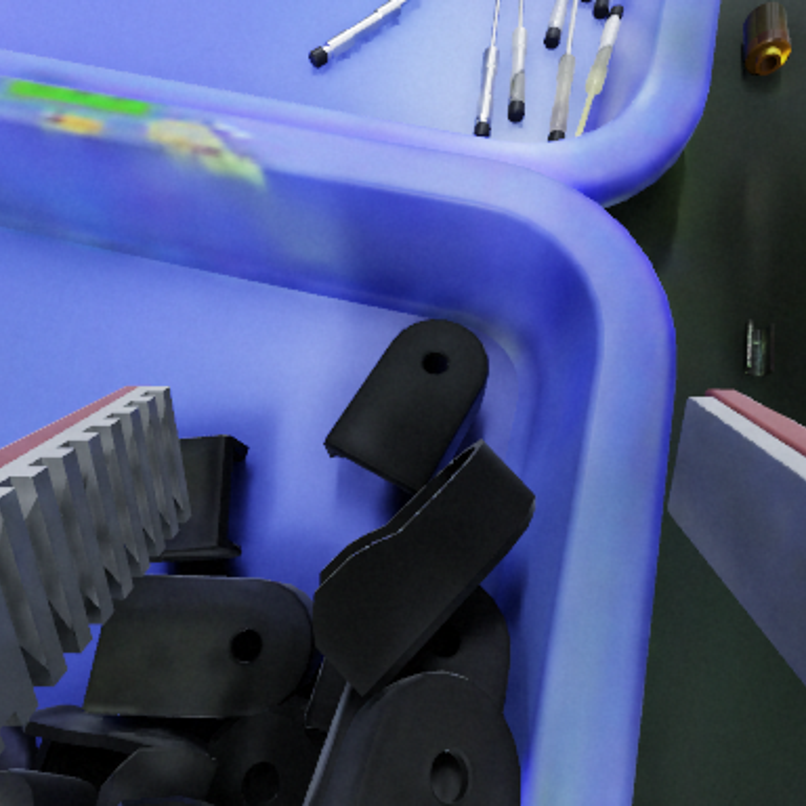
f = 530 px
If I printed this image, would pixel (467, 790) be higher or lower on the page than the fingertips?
Lower.

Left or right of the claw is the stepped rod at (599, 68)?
Right.

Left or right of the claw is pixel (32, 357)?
Left.

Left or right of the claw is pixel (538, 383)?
Right.

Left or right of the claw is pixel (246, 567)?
Left.

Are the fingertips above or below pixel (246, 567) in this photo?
Above.

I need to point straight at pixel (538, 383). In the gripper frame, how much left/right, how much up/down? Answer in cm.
2.9cm to the right, 1.1cm down.

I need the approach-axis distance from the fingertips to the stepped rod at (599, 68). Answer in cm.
Approximately 14.4cm.

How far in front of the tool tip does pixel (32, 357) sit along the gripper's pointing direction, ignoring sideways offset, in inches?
Approximately 3.2in.

